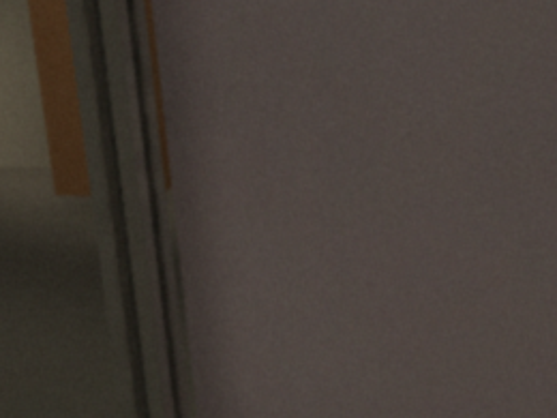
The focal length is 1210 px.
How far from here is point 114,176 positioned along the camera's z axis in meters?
0.64

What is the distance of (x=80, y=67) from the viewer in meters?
0.62

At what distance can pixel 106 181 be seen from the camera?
25.00 inches

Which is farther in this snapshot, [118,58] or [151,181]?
[151,181]

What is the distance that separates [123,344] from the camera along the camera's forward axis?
2.164ft

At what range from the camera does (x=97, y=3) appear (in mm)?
617

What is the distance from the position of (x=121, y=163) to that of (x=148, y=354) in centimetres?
10.7

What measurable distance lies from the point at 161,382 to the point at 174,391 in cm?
2.7

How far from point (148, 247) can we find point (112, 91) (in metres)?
0.08

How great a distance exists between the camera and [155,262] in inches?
25.46

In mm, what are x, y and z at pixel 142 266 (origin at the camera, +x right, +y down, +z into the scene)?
(-72, 31, 641)

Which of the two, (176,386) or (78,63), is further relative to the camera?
(176,386)

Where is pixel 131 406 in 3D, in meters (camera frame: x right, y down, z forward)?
(-0.082, 0.110, 0.669)

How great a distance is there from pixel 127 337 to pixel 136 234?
0.202 ft

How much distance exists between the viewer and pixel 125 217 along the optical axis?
637mm

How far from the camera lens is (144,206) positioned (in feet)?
2.08

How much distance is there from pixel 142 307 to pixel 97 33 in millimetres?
146

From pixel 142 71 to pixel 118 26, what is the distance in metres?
0.03

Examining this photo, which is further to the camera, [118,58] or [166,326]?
[166,326]

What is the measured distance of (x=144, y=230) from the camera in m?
0.64

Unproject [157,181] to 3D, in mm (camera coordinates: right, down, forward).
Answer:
(-65, -15, 647)
